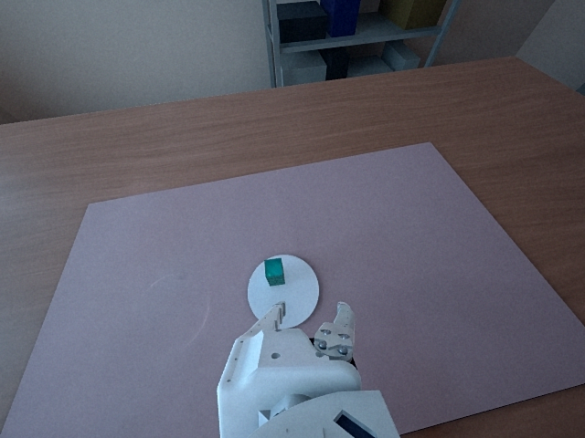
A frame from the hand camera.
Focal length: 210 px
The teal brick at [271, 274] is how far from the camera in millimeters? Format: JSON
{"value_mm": 233}
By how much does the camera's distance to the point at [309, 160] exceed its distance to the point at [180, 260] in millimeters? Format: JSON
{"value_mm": 99}
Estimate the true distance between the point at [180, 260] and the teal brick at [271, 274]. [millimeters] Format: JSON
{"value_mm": 144}
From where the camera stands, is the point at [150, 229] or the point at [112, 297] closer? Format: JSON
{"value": "point at [112, 297]"}
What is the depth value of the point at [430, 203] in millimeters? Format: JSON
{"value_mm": 330}
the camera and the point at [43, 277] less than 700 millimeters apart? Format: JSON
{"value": true}
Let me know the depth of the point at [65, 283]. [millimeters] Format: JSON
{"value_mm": 280}
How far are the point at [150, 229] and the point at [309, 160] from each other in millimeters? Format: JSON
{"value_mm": 284}
